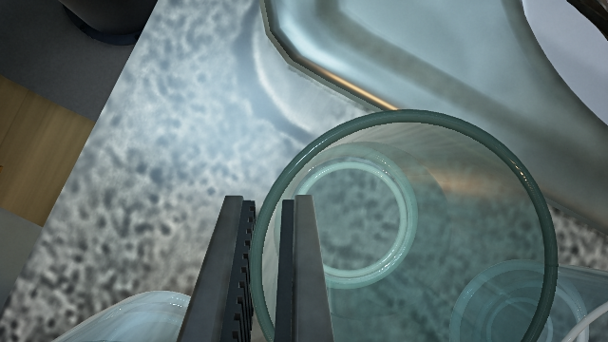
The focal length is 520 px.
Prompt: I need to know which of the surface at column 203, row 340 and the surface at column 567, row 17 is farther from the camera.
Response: surface at column 567, row 17

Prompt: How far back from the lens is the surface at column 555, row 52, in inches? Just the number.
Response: 14.1

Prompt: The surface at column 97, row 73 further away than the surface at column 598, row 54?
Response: Yes

